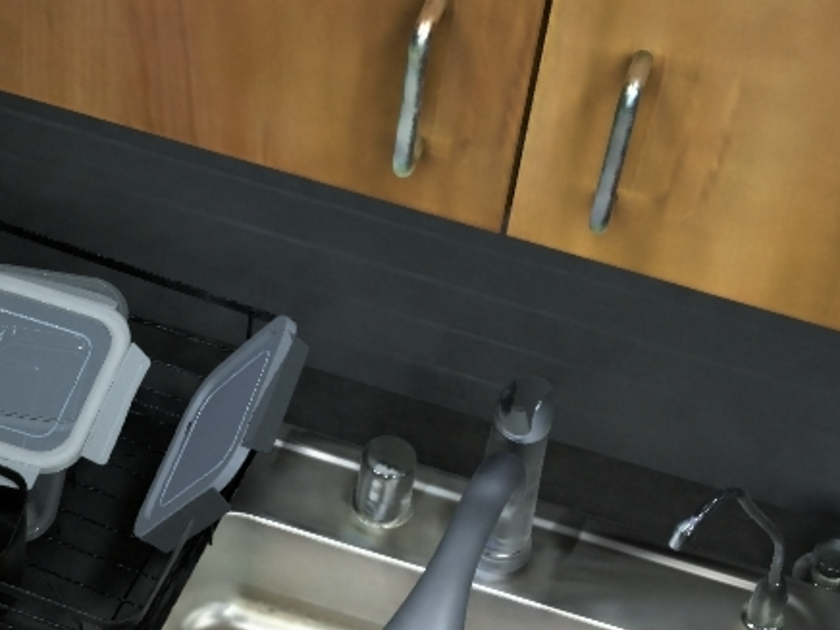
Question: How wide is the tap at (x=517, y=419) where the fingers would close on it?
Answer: To fit around the tap at (x=517, y=419), the fingers should spread 0.04 meters.

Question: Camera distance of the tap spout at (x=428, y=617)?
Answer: The tap spout at (x=428, y=617) lies at roughly 1.40 meters from the camera.

